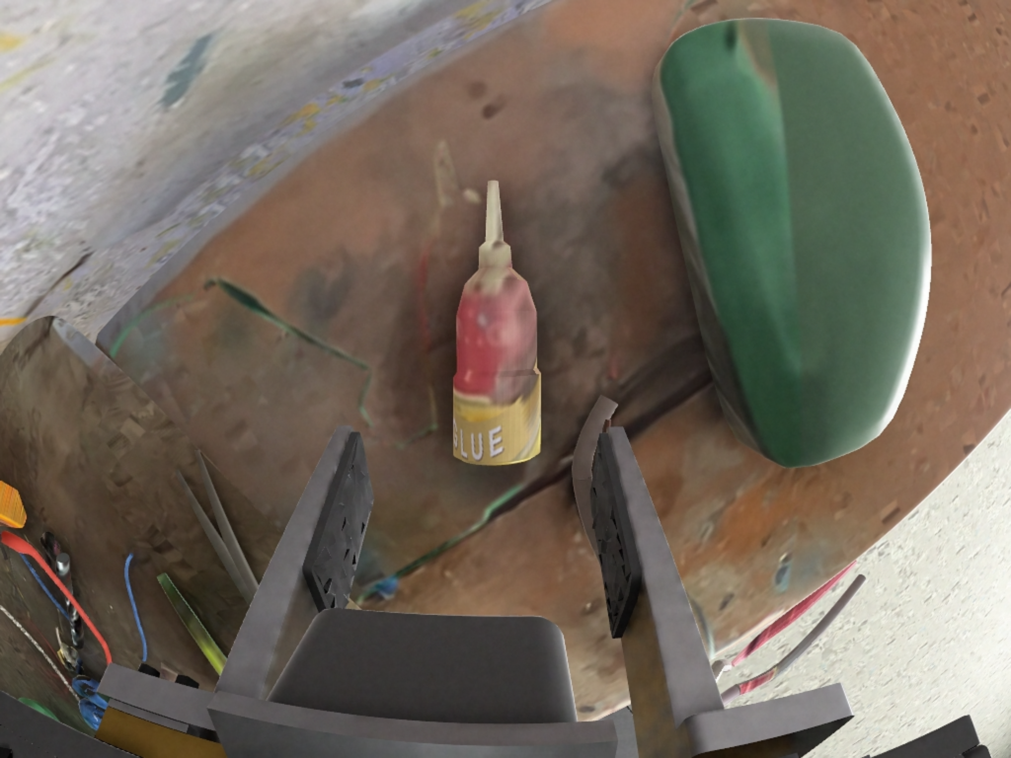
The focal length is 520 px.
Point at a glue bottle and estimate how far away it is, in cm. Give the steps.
Pixel: (500, 314)
Endpoints: (497, 264), (497, 464)
Apparent size = 464 - 264 = 200 px
True size ≈ 7.2 cm
Depth = focal length · true size / apparent size = 520 · 7.2 / 200 = 18.7 cm
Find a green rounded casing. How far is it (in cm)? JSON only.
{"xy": [758, 97], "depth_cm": 14.9}
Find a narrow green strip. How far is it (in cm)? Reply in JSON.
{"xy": [174, 596], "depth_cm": 21.8}
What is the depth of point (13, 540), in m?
0.195
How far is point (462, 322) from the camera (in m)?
0.183
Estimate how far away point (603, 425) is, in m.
0.202
